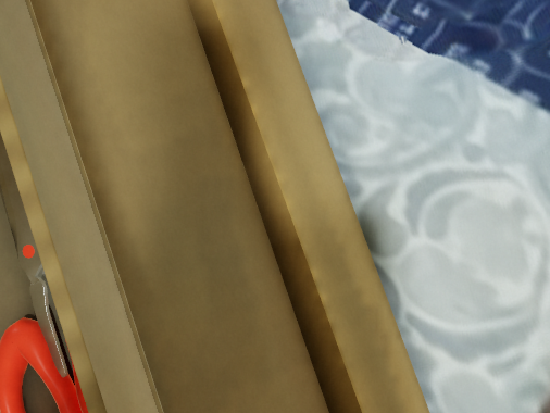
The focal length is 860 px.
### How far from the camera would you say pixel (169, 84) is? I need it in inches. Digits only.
10.5

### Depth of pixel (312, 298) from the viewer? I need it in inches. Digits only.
11.7

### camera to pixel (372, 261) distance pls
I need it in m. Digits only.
0.376

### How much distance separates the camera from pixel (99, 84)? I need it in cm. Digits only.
22.7

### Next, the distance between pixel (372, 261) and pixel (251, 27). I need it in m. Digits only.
0.114

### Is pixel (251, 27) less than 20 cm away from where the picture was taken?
No

